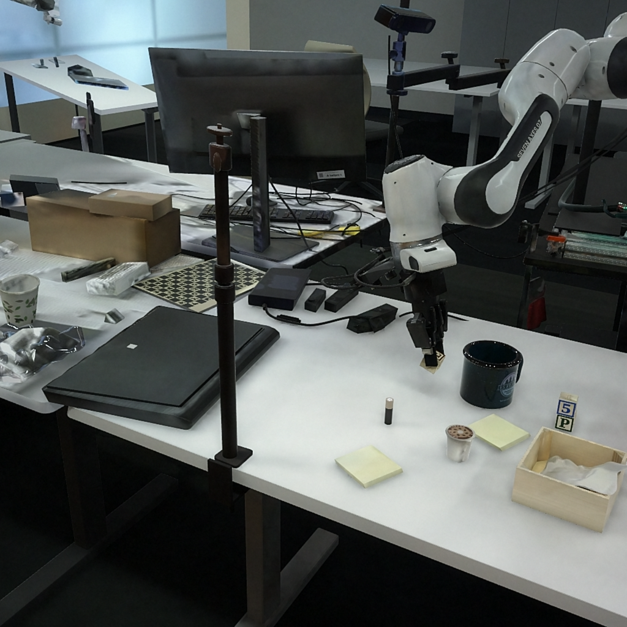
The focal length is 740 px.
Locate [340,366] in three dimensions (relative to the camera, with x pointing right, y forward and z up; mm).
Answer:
(53, 1490, -106)

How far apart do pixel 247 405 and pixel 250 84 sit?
99.3cm

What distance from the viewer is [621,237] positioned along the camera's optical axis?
1.74 m

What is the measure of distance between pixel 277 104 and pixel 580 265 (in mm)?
887

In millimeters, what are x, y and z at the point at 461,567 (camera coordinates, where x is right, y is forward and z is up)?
(203, 1015, -347)

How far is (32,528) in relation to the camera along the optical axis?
2.17m

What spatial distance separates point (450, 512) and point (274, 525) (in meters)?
0.76

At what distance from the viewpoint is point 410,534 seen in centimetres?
104.4

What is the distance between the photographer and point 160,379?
4.478 feet

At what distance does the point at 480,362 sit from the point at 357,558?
99.2cm

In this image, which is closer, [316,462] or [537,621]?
[316,462]

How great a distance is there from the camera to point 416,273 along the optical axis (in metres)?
1.25

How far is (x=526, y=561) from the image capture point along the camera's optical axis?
100.0 cm

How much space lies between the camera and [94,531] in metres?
2.06

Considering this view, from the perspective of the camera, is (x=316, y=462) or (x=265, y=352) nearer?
(x=316, y=462)

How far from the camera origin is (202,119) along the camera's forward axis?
2.02m
